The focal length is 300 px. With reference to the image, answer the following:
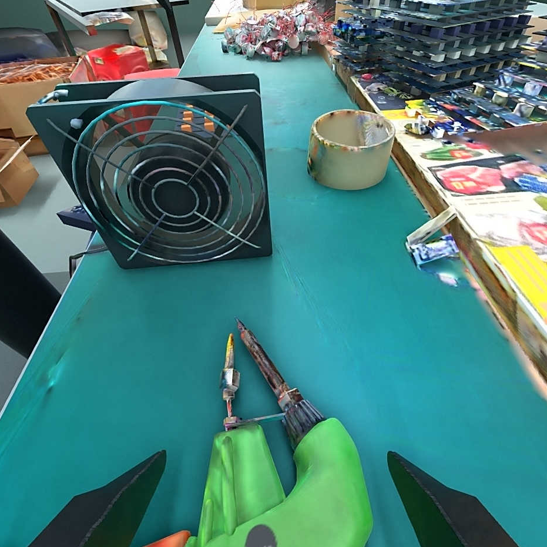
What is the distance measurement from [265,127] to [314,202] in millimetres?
184

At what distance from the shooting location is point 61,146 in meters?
0.17

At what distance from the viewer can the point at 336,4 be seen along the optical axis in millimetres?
637

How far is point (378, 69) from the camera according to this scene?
473 mm

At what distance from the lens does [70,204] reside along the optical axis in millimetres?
1619

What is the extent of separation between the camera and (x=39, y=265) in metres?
1.32

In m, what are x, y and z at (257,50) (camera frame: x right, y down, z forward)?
(-0.034, -0.490, 0.644)

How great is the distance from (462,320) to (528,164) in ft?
0.64

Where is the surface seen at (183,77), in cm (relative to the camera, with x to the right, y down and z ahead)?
(-5.3, -11.6, 17.4)

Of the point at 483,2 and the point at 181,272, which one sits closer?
the point at 181,272

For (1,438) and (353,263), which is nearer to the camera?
(1,438)

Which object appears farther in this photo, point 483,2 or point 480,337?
point 483,2

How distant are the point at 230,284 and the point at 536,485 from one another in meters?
0.20

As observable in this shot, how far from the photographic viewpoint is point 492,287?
0.20 meters

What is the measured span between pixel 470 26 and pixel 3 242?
2.417 ft

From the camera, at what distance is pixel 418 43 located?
1.111ft

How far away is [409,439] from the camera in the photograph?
0.15 metres

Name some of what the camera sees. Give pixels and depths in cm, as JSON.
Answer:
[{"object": "green soldering gun", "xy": [257, 526], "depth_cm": 11.3}, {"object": "round container", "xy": [356, 141], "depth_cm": 33.4}, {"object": "black square fan", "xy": [192, 194], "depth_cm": 19.6}]
